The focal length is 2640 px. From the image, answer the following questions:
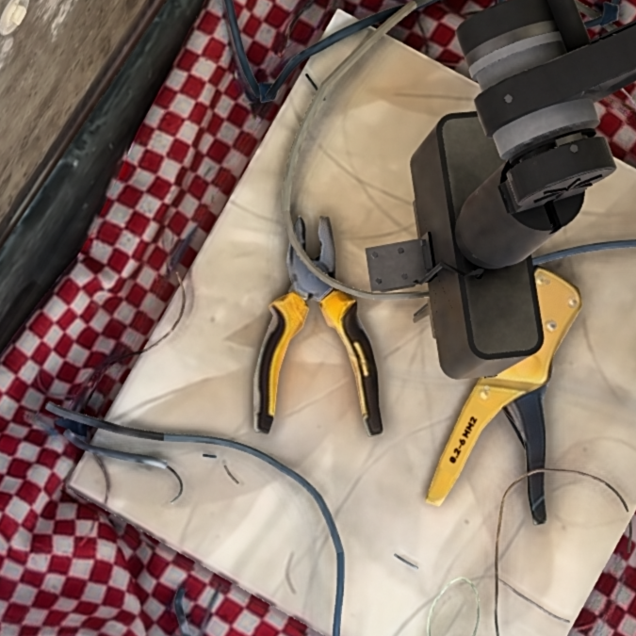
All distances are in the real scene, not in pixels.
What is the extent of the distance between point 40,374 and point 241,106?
0.744ft

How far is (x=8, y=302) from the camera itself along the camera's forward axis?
1.720 metres

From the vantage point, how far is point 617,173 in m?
1.701

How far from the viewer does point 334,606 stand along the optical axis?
1.670 metres

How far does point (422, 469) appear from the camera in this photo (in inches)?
66.12

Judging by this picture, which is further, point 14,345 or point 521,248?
point 14,345

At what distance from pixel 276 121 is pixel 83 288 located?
167 millimetres

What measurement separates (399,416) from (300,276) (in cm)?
11.0

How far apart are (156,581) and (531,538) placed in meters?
0.242

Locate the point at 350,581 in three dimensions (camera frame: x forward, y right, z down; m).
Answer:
(1.672, 0.020, 0.167)

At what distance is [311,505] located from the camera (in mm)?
1679

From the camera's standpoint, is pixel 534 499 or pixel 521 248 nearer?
pixel 521 248

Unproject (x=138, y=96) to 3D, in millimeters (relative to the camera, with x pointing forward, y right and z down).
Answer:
(1745, -118, -146)

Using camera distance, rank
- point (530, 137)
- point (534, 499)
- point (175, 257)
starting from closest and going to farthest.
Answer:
point (530, 137) → point (534, 499) → point (175, 257)

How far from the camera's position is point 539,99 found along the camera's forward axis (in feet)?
4.480

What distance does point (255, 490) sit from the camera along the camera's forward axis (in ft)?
5.519

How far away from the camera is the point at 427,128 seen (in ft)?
5.611
